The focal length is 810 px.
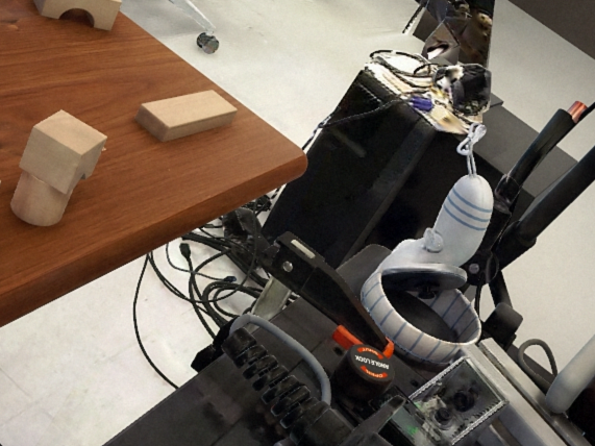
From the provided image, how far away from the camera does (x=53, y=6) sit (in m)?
0.67

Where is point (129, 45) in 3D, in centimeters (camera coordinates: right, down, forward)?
(-14.4, -15.3, 70.7)

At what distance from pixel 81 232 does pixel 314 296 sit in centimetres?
15.6

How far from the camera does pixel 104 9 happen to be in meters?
0.69

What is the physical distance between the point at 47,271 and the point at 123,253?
0.06 metres

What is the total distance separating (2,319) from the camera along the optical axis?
0.42 m

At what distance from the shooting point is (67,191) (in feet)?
1.49

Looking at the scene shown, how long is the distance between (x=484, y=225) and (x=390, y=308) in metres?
0.09

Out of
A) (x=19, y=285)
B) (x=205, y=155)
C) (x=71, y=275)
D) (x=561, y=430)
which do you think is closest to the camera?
(x=19, y=285)

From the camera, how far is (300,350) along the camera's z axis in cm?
50.2

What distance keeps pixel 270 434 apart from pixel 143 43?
0.41 m

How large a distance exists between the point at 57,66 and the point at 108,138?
0.09 metres

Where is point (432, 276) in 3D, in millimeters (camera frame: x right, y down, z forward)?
(100, 40, 600)

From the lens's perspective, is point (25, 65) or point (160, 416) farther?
point (25, 65)

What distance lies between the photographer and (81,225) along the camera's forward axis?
49.1 centimetres

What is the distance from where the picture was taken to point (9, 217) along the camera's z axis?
0.47 m

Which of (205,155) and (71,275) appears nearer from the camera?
(71,275)

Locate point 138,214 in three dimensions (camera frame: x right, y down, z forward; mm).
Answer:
(-101, -6, 524)

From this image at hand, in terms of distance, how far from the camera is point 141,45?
717 millimetres

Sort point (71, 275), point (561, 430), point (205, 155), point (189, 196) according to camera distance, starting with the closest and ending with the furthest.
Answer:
point (71, 275)
point (561, 430)
point (189, 196)
point (205, 155)

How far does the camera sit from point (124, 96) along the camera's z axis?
0.63 metres

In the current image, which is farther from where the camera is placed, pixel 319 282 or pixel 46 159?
pixel 319 282

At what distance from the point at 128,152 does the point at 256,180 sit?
0.10m
